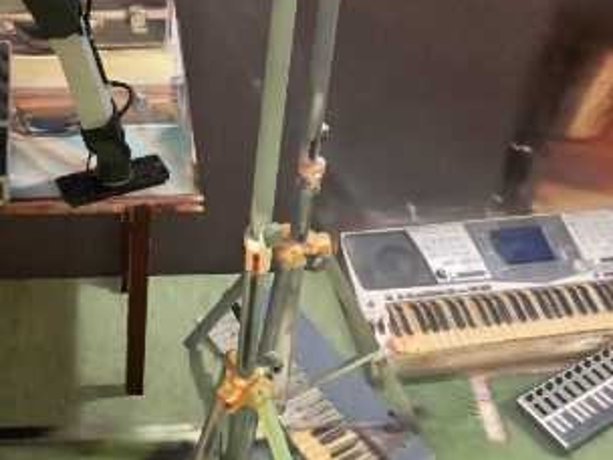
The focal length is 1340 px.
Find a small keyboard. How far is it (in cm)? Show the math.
Pixel: (583, 392)
Edges: (567, 369), (606, 431)
Apparent size = √((606 − 567)² + (431 − 369)²) = 73 px
Physical size ≈ 16.5 cm
Depth = focal length × physical size / apparent size = 1340 × 16.5 / 73 = 302.9 cm
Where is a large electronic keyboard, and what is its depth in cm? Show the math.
Pixel: (478, 313)
Edges: (553, 213), (567, 357)
Apparent size = √((567 − 553)² + (357 − 213)²) = 145 px
Physical size ≈ 37.5 cm
Depth = focal length × physical size / apparent size = 1340 × 37.5 / 145 = 346.6 cm
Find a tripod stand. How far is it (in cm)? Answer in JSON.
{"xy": [289, 279], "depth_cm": 257.4}
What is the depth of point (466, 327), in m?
3.125
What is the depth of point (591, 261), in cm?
330.5
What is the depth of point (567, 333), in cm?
314.7
